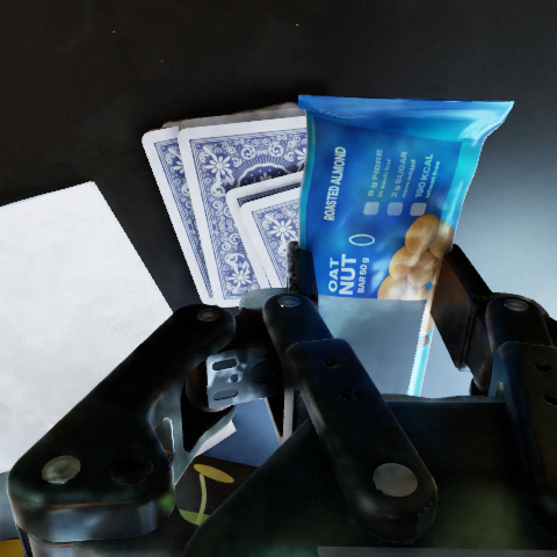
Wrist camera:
(1) What is the distance that the fingertips are from the playing card at (225, 161)? (Unit: cm)
Solution: approx 7.9 centimeters
